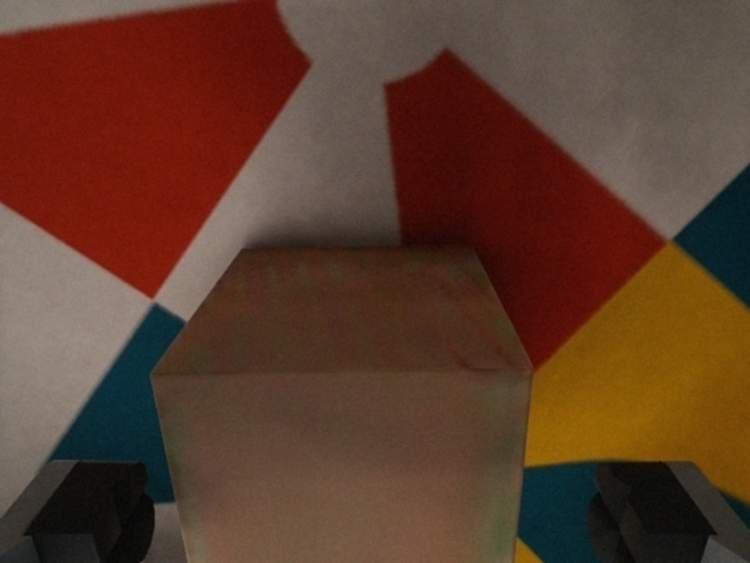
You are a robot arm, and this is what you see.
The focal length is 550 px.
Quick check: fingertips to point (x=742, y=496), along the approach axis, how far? About 1.4 inches, forward only.
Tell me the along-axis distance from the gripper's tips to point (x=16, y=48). Estimated 2.3 inches.
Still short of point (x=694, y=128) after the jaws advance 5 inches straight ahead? No
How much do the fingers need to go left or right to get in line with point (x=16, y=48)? About 3.1 inches to the left, I think.
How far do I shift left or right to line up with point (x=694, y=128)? About 3.0 inches to the right.
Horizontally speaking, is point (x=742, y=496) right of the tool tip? Yes
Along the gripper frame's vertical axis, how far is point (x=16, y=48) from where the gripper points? Shift 2.8 inches up.
